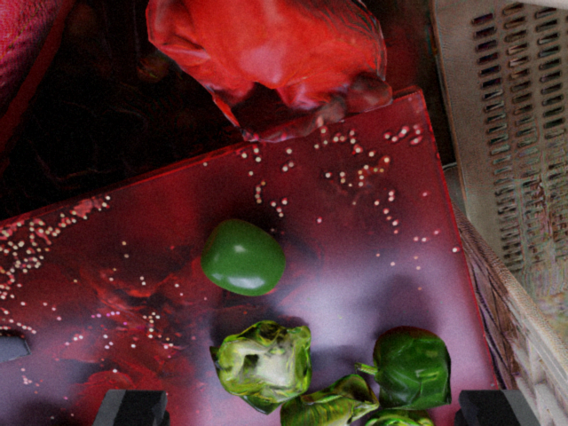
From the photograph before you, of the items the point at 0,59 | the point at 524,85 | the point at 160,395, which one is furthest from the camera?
the point at 524,85

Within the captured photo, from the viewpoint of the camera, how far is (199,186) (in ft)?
1.416

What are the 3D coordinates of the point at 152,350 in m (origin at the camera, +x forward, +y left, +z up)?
(0.514, 0.136, -0.141)

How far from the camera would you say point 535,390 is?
1.686 feet

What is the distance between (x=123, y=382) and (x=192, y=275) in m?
0.161

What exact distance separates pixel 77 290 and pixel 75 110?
0.875ft

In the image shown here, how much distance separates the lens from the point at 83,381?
1.746 feet

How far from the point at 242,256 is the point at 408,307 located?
190 millimetres

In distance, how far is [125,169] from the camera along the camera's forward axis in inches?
25.19

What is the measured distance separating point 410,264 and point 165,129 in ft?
1.083

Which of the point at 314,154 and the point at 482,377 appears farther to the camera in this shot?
the point at 482,377

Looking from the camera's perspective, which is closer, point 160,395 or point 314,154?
point 160,395

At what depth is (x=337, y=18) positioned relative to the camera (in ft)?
1.195

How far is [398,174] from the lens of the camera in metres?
0.429

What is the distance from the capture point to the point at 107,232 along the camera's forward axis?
451 mm

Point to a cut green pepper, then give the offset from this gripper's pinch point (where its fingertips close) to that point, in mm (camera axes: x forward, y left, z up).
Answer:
[254, 374], offset (345, 36, -103)

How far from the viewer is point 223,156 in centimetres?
41.9

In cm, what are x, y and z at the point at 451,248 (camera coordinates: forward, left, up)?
(46.3, -15.5, -3.3)
